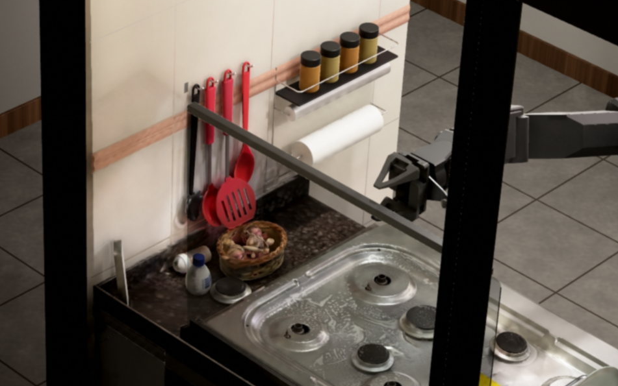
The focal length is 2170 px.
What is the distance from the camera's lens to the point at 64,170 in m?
4.23

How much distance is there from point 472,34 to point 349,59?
132.1 centimetres

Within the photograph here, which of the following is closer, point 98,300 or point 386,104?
point 98,300

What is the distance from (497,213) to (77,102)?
1043 mm

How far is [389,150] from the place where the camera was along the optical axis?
492.1cm

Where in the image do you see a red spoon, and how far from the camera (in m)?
(247, 87), 4.411 m

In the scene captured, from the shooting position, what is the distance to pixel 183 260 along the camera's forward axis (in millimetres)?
4451

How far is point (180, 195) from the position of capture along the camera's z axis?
442.7cm

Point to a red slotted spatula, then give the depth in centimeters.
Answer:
[227, 91], 436.7 centimeters

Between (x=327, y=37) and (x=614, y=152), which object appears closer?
(x=614, y=152)

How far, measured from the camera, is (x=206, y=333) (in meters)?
4.21

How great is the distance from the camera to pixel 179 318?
434.5cm

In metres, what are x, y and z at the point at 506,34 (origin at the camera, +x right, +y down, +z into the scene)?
(0.292, -0.236, 3.205)

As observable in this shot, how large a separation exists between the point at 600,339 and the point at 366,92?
31.89 inches

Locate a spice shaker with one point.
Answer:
(311,65)

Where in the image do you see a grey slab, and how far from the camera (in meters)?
(118, 259), 4.274 meters

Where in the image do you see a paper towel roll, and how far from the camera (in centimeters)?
(361, 129), 466.2 centimeters

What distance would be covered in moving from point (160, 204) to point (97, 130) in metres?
0.29

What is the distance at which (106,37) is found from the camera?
159.79 inches

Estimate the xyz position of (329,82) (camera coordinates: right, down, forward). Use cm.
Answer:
(4.4, -23.3, 454.7)

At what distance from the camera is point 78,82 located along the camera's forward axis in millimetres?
4084

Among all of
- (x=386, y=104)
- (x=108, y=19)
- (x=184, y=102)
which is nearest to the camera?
(x=108, y=19)
